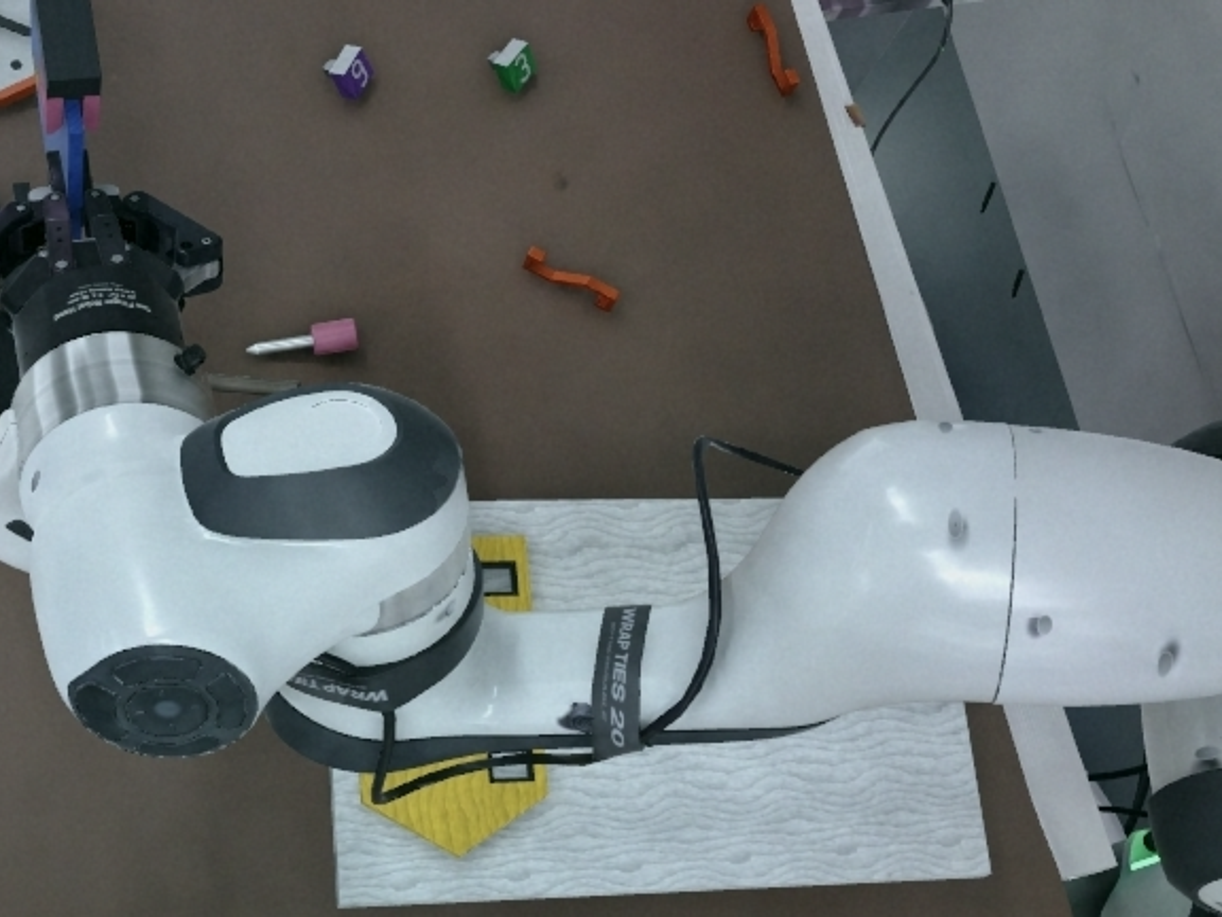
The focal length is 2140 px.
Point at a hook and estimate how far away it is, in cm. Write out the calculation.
Pixel: (605, 293)
Edge pixels: (526, 256), (615, 302)
Size in the image = √((615 − 526)² + (302 − 256)²) = 100 px
Actual size ≈ 6.5 cm
Distance = focal length × actual size ÷ size in the image = 2140 × 6.5 ÷ 100 = 139.1 cm
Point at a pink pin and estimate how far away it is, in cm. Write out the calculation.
Pixel: (346, 334)
Edge pixels: (246, 351), (355, 333)
Size in the image = √((355 − 246)² + (351 − 333)²) = 110 px
Actual size ≈ 7.0 cm
Distance = focal length × actual size ÷ size in the image = 2140 × 7.0 ÷ 110 = 136.2 cm
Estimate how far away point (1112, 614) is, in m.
0.792
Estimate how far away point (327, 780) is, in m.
1.263
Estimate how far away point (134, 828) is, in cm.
123.2
